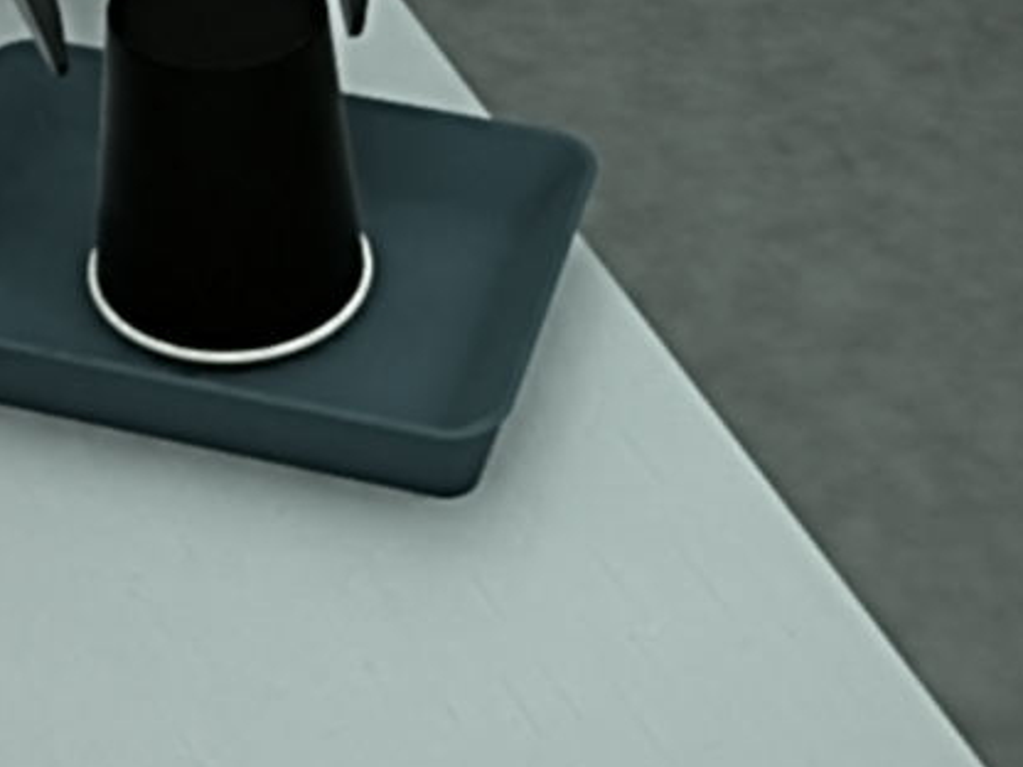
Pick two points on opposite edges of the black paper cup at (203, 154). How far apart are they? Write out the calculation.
Actual size ~ 7.4 cm
Edges: (98, 154), (351, 154)
Apparent size = 351 - 98 = 253 px
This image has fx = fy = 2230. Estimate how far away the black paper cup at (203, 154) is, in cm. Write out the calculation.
Depth = focal length * actual size / apparent size = 2230 * 7.4 / 253 = 65.2 cm
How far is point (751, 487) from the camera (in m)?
0.655
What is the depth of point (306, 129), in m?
0.634
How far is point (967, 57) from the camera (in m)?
2.119
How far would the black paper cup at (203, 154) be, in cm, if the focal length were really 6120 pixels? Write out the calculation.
Depth = focal length * actual size / apparent size = 6120 * 7.4 / 253 = 179.0 cm
